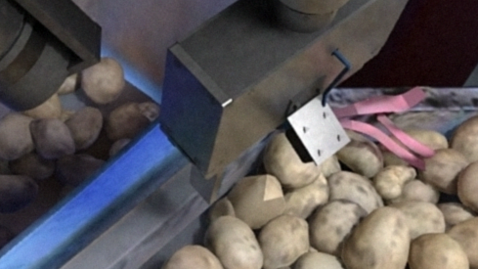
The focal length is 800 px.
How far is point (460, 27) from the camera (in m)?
0.854
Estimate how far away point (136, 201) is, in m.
0.728
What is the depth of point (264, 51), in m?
0.401
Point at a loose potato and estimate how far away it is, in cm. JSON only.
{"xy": [374, 245], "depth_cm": 59.3}
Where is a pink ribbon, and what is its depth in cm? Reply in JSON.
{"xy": [405, 100], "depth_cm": 68.5}
